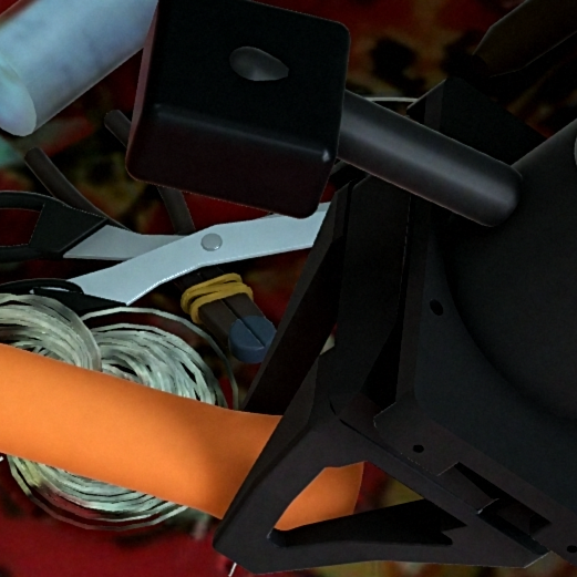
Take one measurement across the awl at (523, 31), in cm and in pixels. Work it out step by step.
Real size ≈ 1.5 cm
Edges: (510, 12), (540, 57)
Size in the image = √((540 − 510)² + (57 − 12)²) = 54 px
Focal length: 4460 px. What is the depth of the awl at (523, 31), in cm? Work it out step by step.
Distance = focal length × real size ÷ size in the image = 4460 × 1.5 ÷ 54 = 123.9 cm
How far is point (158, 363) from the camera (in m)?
1.189
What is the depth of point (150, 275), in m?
1.206
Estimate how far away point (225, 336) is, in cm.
119.6
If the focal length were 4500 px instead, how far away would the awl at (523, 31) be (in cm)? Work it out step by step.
Distance = focal length × real size ÷ size in the image = 4500 × 1.5 ÷ 54 = 125.0 cm
